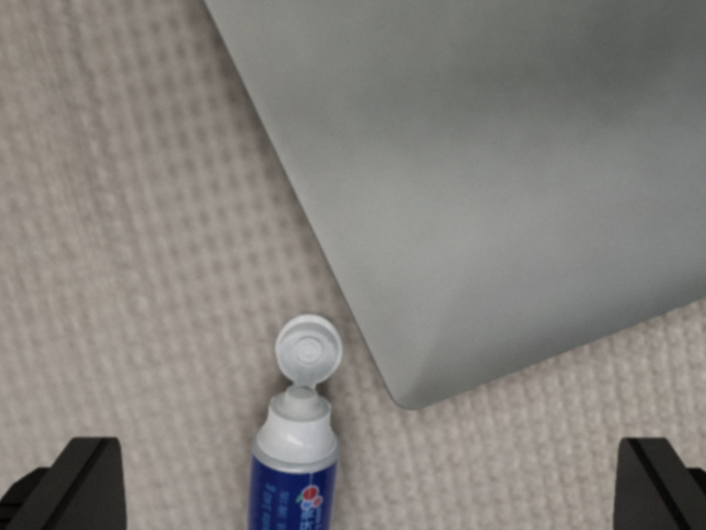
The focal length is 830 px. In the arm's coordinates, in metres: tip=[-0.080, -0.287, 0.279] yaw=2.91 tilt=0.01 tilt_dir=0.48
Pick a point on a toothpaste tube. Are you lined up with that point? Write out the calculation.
Toothpaste tube: pixel (291, 427)
Where the gripper would land: (381, 212)
Offset right in the image ≈ -0.036 m
Offset up in the image ≈ -0.086 m
Image right, in the arm's axes = (cos(yaw), sin(yaw)) = (cos(2.91), sin(2.91)) = (-0.973, 0.230)
Image up, in the arm's axes = (-sin(yaw), cos(yaw)) = (-0.230, -0.973)
Move = offset right × image right + offset up × image up = -0.036 × (-0.973, 0.230) + (-0.086) × (-0.230, -0.973) = (0.055, 0.075) m
Target = tip + move = (-0.080, -0.287) + (0.055, 0.075) = (-0.025, -0.212) m
Length of the move = √(0.055² + 0.075²) = 0.093 m
Lined up (within 0.02 m)? 0.093 ≥ 0.02, so no
